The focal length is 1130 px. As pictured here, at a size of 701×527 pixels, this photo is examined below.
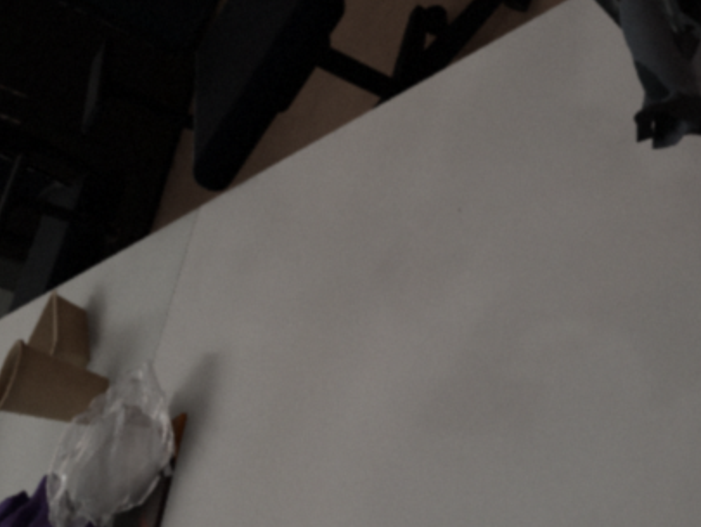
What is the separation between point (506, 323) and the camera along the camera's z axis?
1.906 ft

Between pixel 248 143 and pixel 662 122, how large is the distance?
1862 millimetres

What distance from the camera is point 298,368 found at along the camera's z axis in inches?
31.29

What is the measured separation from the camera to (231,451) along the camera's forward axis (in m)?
0.850

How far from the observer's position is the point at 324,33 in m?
2.002

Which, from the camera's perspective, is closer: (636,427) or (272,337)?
(636,427)

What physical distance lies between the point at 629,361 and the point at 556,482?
65mm

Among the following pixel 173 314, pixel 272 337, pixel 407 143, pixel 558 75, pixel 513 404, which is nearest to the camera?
pixel 513 404

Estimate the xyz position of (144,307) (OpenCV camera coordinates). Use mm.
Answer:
(-212, 46, 1195)

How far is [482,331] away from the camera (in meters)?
0.599

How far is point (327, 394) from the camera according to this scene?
73.9cm

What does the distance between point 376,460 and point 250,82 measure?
1510 mm

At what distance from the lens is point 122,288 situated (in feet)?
4.279

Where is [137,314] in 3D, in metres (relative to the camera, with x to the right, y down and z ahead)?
(-0.221, 0.053, 1.209)

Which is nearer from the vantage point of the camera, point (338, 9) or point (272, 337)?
point (272, 337)

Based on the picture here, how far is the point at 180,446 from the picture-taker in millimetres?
950

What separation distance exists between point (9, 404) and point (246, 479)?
43.6 centimetres

